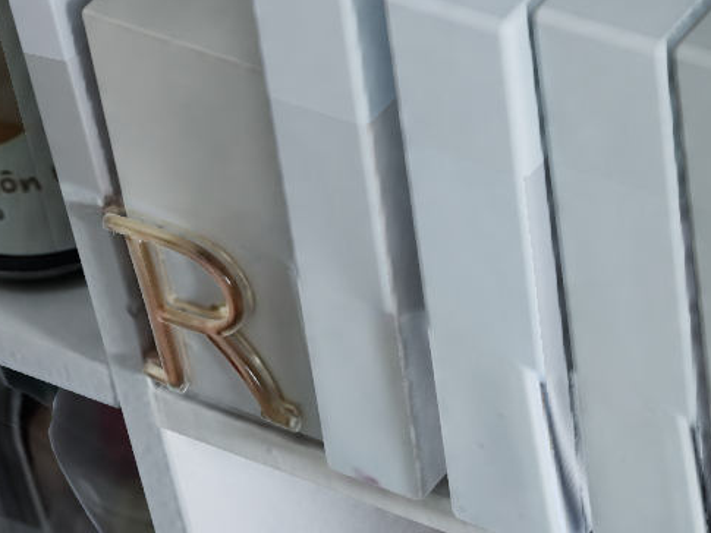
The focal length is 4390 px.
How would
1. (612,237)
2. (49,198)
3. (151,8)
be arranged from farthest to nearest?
(49,198), (151,8), (612,237)

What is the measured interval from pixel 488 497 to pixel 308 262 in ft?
0.14

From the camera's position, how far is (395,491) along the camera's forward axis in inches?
24.14

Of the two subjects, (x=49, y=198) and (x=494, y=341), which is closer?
(x=494, y=341)

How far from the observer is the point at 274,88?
0.57 m

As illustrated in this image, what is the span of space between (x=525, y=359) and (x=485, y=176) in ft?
0.10

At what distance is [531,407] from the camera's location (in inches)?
22.84

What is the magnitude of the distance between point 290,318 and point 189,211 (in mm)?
20

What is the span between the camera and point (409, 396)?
23.56 inches

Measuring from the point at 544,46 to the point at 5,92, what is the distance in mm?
125

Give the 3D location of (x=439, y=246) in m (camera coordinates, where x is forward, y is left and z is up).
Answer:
(0.570, -0.011, 0.003)

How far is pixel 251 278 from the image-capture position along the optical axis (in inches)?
24.02

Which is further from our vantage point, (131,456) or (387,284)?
(131,456)

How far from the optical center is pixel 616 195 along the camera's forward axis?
0.55m

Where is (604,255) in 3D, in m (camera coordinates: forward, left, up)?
(0.557, -0.032, 0.001)

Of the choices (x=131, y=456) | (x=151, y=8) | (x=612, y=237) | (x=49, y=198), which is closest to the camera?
(x=612, y=237)

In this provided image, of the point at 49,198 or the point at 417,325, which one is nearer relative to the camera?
the point at 417,325

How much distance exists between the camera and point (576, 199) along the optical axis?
0.55m

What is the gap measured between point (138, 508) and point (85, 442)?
0.053 ft

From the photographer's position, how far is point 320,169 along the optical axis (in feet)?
1.89

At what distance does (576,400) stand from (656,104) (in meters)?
0.06

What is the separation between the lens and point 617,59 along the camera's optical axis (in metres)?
0.53

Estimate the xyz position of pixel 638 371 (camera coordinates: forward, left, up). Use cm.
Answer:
(56.8, -3.7, -1.4)
